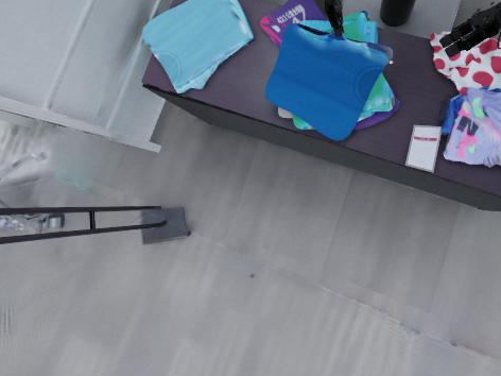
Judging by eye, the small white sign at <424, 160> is ninety-five centimetres from the camera.
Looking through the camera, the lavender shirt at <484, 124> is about eighty-nine centimetres away.
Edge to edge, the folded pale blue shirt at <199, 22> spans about thirty-five centimetres.
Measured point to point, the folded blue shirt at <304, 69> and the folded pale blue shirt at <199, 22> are forty-seven centimetres apart.
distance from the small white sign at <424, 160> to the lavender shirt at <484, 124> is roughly eighteen centimetres
